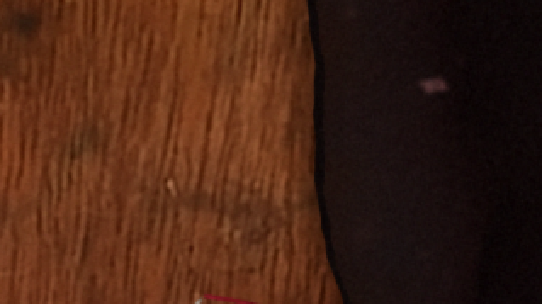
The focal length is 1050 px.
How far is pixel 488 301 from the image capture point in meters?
0.218

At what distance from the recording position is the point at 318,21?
0.651 ft

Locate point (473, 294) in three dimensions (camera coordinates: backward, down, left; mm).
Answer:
(-215, 28, -40)

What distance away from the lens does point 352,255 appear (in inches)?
8.26

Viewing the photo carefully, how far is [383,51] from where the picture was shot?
0.199 metres

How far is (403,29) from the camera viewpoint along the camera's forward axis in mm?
198

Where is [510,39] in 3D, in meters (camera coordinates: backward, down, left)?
(-0.203, -0.021, -0.045)

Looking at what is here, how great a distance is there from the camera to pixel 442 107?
0.203 metres

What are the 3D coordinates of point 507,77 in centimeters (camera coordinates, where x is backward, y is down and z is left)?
(-20.5, -1.4, -4.5)

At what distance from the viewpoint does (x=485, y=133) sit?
0.208m

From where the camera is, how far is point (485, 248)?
21.3 centimetres

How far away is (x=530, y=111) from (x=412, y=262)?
0.121 ft

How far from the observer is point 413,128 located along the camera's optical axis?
0.666 ft

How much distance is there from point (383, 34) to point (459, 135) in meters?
0.026
